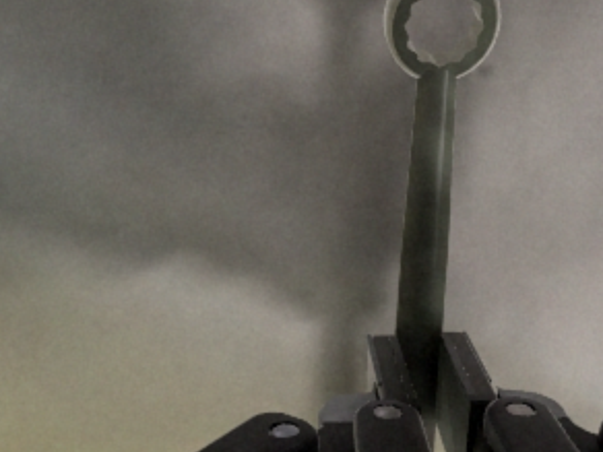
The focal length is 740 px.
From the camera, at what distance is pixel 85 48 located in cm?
18.7

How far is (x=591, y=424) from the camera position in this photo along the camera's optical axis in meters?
0.212

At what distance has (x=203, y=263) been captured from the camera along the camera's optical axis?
0.656 feet

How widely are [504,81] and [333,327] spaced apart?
77mm

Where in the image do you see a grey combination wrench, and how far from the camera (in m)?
(434, 240), 0.159 m

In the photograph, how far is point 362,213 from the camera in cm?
19.7

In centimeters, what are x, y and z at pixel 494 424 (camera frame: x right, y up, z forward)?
(3.3, -3.4, 12.3)

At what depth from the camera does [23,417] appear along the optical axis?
0.211 m

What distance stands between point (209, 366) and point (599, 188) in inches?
4.54

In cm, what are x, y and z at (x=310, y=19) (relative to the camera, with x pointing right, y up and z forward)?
(0.2, 4.8, 18.6)

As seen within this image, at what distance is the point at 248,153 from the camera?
19.3 cm

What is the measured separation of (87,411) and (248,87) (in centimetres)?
10.3

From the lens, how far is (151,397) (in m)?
0.209

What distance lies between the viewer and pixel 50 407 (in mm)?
210
